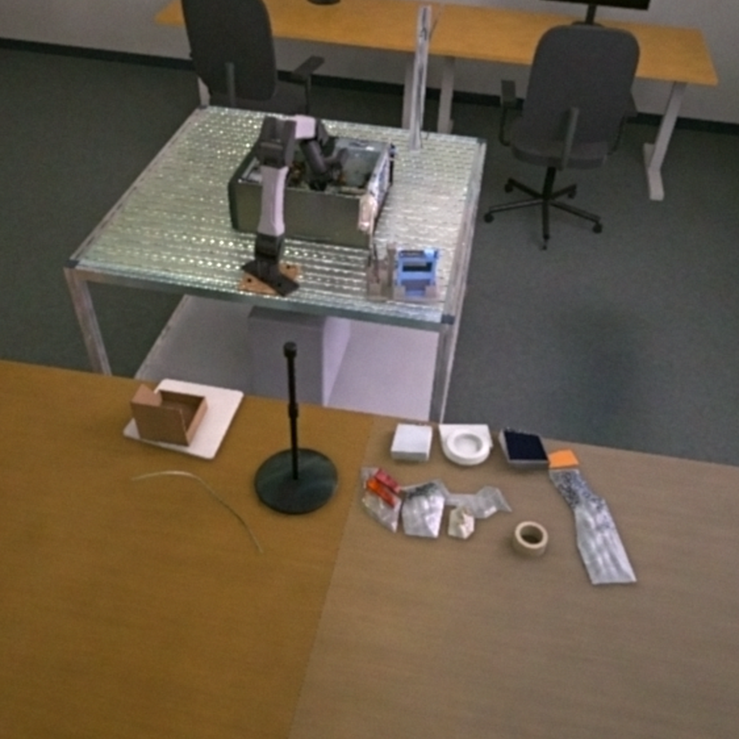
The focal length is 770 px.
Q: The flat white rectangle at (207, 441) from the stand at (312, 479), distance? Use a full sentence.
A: The segment joining the flat white rectangle at (207, 441) and the stand at (312, 479) has a length of 30 cm.
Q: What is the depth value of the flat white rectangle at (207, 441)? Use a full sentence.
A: In this image, the depth of the flat white rectangle at (207, 441) is roughly 194 cm.
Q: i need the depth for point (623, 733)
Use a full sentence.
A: Looking through the camera, point (623, 733) is about 144 cm away.
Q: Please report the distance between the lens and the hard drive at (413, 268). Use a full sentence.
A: Measured from the camera, the hard drive at (413, 268) is 223 cm away.
